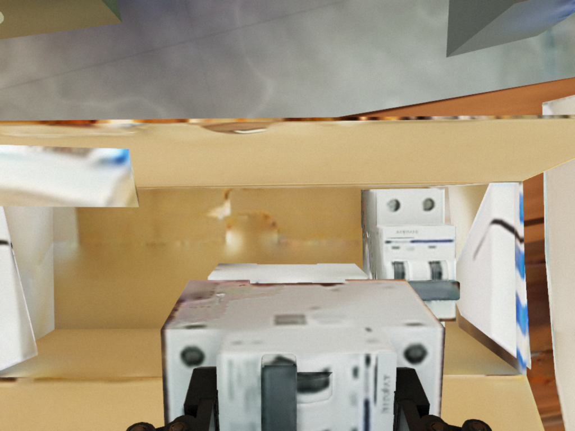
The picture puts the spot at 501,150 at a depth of 0.199 m.
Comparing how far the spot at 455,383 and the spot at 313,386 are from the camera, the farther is the spot at 455,383.
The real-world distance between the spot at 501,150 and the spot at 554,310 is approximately 0.177 m.
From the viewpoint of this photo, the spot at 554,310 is 0.330 m away.
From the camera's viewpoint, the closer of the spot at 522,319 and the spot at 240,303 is the spot at 240,303.
